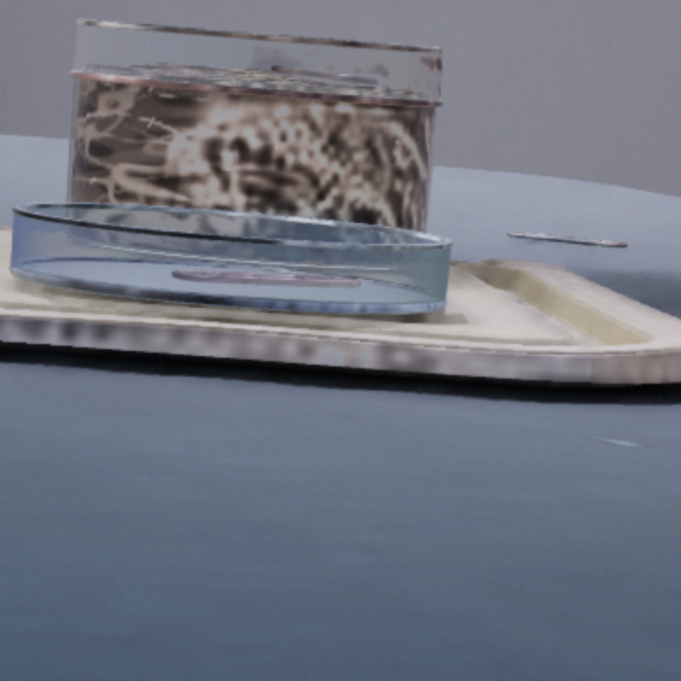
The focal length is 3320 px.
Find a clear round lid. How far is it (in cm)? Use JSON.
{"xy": [339, 279], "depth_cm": 43.0}
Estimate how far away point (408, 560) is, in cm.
27.5
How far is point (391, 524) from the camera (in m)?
0.295
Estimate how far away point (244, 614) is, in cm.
24.4
